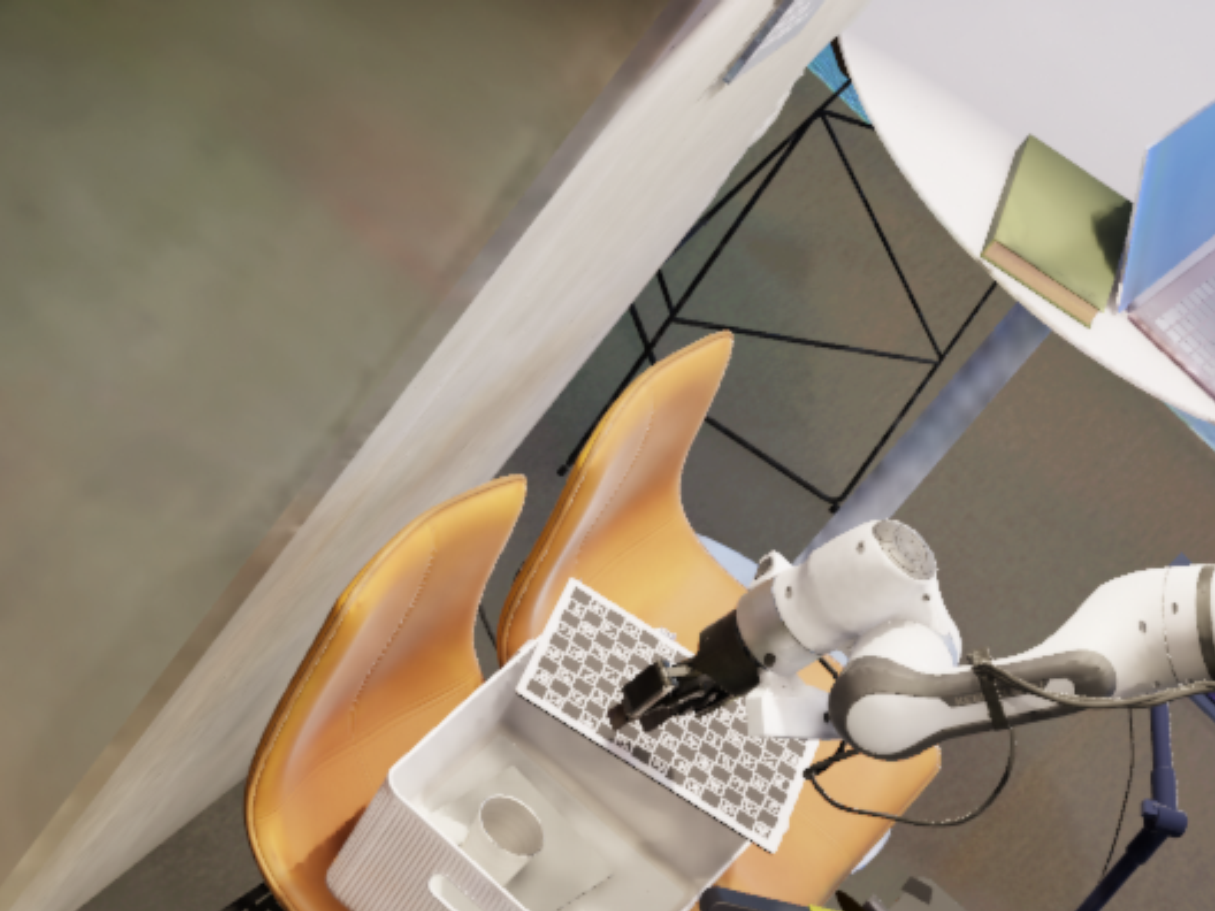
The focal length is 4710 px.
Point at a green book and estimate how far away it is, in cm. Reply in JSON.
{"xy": [1073, 215], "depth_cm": 525.5}
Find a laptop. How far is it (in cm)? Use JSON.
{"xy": [1190, 302], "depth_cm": 529.7}
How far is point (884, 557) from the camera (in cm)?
428.5
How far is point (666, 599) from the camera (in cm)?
504.2
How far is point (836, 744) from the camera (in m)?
5.03
